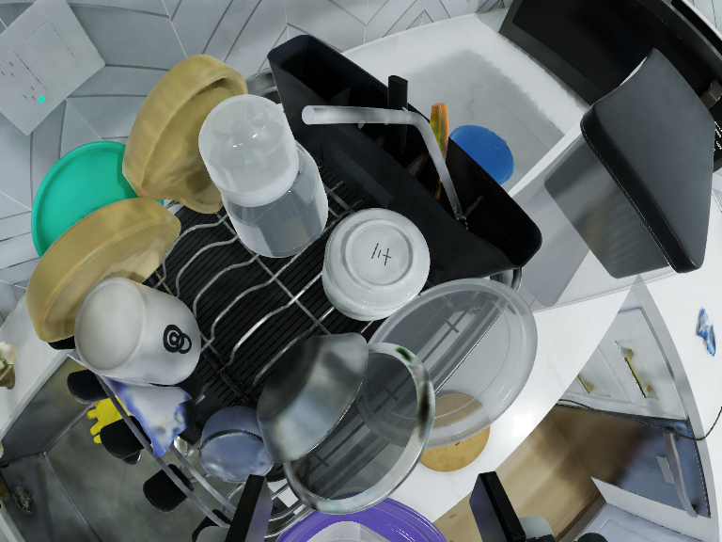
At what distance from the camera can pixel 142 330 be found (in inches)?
7.29

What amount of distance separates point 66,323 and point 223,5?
0.377 metres

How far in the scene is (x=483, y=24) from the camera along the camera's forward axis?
20.83 inches

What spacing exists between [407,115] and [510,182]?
37.2cm

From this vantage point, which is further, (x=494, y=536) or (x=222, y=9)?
(x=222, y=9)

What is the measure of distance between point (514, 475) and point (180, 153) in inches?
65.93

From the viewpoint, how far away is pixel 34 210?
160 mm

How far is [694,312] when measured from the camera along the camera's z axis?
398 mm

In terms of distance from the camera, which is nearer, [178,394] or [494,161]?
[178,394]

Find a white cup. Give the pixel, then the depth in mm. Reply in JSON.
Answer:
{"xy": [369, 258], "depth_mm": 217}

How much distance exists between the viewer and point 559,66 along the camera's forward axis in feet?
1.534

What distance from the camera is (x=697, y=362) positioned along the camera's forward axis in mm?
372

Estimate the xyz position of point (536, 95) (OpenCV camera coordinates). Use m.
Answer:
(0.341, -0.341, 0.477)

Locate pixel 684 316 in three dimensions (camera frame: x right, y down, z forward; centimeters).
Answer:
(67.0, 9.4, 39.4)

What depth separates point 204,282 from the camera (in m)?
0.343

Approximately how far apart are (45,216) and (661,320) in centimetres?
89.3

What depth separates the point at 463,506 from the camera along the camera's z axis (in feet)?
3.626

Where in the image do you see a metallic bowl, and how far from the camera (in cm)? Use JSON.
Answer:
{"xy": [301, 393], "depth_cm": 18.9}

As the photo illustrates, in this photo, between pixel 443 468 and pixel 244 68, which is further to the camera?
pixel 244 68
